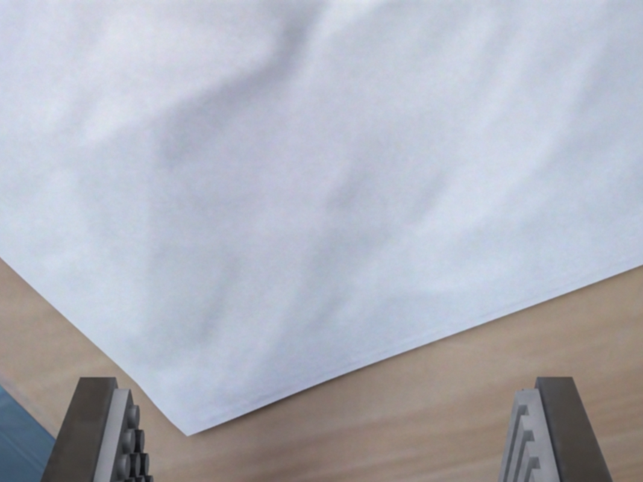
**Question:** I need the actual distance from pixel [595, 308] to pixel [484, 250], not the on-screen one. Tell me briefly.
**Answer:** Roughly 4.3 centimetres.

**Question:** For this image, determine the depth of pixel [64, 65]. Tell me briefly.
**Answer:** Roughly 22.3 centimetres.

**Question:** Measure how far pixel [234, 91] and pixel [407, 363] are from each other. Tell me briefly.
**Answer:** approx 11.0 centimetres

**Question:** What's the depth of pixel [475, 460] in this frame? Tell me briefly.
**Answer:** 32.3 centimetres or so.

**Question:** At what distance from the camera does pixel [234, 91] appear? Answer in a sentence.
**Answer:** It's roughly 22.7 centimetres from the lens.

